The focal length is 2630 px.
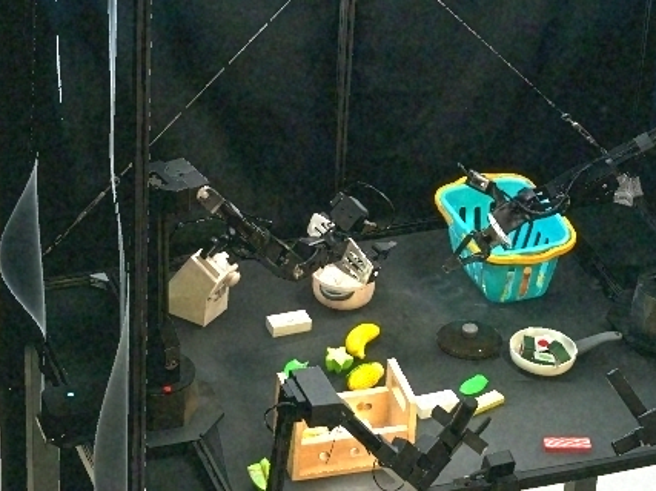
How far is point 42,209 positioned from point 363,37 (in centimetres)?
63.9

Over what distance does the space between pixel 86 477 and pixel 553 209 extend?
3.723 ft

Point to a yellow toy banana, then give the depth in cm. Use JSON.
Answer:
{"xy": [358, 338], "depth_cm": 451.0}

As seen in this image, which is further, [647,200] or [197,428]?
[647,200]

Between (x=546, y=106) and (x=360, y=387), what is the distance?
0.75 m

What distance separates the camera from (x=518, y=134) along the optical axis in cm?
486.0

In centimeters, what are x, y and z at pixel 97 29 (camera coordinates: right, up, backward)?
(-38.8, 36.4, -442.7)

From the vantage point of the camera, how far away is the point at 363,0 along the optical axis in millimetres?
4585

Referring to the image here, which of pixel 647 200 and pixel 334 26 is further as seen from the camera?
pixel 647 200

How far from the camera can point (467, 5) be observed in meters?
4.67

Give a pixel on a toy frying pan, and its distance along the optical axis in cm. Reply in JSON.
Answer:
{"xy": [598, 339], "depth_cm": 453.7}

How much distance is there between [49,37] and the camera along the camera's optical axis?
440.3cm

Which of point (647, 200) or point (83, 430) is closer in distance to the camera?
point (83, 430)

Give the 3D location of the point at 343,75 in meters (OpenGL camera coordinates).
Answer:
(0.027, 0.298, -4.623)

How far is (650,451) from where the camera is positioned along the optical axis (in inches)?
170.44

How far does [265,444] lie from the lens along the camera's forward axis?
14.093 ft

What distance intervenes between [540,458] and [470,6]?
862mm

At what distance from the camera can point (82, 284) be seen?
4661 mm

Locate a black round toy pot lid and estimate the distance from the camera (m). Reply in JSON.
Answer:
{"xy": [455, 342], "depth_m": 4.536}

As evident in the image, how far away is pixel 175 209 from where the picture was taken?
408.1 cm
